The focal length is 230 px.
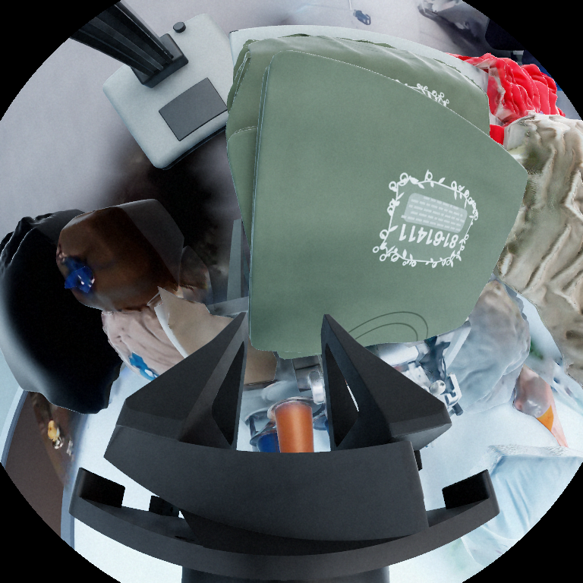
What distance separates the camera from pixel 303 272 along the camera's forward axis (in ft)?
0.550

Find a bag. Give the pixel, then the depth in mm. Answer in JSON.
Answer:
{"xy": [527, 383], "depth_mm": 550}

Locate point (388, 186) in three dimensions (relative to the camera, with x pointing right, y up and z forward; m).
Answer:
(0.066, 0.071, 0.138)

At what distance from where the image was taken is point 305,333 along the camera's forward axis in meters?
0.207

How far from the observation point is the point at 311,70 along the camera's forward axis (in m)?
0.088

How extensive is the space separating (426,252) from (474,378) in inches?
23.76

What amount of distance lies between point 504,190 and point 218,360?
281 mm

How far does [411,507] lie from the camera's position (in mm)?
26

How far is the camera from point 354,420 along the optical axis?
8.9 cm

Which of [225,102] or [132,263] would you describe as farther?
[225,102]

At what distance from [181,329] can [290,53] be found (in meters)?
0.404

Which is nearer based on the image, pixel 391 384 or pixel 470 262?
pixel 391 384

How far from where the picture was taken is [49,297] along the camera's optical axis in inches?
17.44

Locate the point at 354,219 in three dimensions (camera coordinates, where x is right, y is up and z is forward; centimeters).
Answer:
(4.3, 4.9, 14.8)

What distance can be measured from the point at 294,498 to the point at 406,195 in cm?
17.6

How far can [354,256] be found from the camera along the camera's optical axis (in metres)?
0.167

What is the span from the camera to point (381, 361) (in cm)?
6.9

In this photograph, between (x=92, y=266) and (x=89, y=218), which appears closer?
(x=89, y=218)
